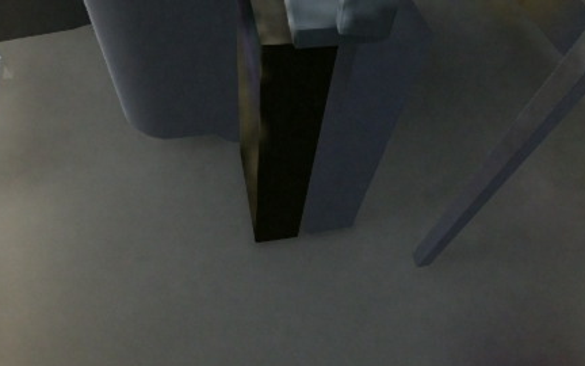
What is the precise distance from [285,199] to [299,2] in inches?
13.50

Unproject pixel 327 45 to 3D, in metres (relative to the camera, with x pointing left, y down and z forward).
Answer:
(-0.036, -0.143, 0.425)

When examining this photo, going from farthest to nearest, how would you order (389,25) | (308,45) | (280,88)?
(280,88), (308,45), (389,25)

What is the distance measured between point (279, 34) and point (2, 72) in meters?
0.809

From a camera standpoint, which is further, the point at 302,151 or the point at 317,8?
the point at 302,151

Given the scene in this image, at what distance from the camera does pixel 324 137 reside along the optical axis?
2.026ft

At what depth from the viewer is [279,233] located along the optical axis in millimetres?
795

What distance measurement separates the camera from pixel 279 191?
66.6 centimetres

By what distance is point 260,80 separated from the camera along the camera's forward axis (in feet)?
1.514

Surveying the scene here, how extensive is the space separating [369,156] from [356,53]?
215 mm

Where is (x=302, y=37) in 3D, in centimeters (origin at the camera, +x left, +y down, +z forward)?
(-1.0, -14.5, 40.9)

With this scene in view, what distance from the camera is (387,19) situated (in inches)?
14.99

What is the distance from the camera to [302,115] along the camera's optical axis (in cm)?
52.3

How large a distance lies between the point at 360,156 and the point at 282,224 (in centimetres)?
21.4

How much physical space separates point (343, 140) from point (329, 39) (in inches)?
7.55

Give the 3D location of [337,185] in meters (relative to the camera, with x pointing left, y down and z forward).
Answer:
(-0.076, 0.003, 0.690)

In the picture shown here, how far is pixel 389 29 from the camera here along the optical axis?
1.277 feet

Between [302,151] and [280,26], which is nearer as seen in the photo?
[280,26]

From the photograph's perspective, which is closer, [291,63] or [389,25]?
[389,25]

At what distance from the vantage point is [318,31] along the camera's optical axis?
1.338ft

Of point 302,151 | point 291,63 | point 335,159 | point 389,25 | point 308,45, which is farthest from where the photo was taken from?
point 335,159

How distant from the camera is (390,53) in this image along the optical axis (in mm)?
466

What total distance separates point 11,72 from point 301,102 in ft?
2.742
